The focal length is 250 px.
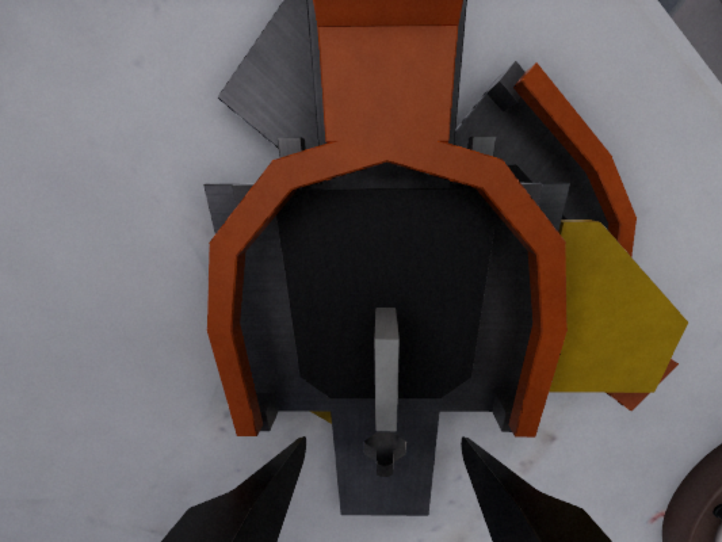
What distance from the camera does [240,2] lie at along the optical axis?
73 mm

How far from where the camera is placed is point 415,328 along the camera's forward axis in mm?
63

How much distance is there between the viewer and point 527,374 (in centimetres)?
6.0

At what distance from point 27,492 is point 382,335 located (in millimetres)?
153

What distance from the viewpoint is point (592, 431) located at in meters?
0.107

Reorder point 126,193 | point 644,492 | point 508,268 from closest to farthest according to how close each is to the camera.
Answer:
point 508,268, point 126,193, point 644,492

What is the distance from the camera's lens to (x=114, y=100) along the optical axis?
0.078 meters

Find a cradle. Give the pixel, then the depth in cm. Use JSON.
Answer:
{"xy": [411, 297], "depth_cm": 6.0}

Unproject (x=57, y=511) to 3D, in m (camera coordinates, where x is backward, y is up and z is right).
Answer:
(-0.106, -0.092, -0.114)

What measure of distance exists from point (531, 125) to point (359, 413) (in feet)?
0.356

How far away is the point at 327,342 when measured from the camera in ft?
0.219

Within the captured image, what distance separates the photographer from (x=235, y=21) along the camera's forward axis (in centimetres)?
7.4

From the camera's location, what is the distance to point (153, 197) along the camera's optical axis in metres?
0.083

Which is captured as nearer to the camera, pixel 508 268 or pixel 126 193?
pixel 508 268

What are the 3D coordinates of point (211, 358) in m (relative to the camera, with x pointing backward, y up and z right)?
(-0.095, -0.031, -0.052)

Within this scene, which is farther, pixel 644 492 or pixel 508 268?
pixel 644 492

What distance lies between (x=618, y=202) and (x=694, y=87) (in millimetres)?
58

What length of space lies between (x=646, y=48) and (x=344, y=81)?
111 millimetres
